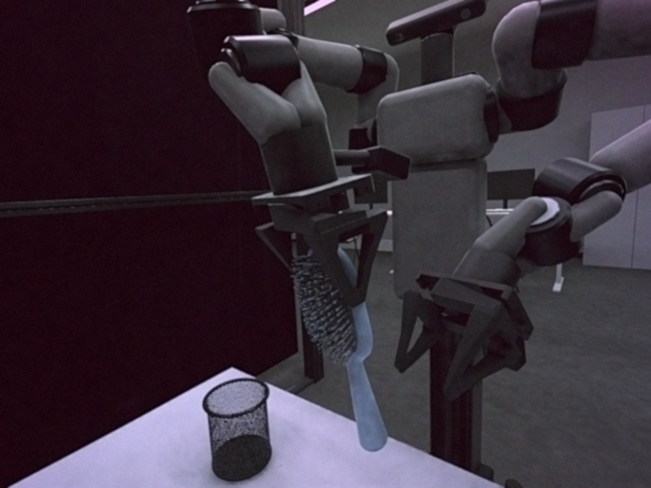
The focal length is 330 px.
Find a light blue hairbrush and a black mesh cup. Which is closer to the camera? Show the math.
Light blue hairbrush: pixel (355, 321), depth ≈ 28.6 cm
Black mesh cup: pixel (226, 469), depth ≈ 45.9 cm
Compare the depths: 28.6 < 45.9
Closer: light blue hairbrush
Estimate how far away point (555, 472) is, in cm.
117.7
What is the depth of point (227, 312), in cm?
160.9
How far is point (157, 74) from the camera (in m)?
1.306
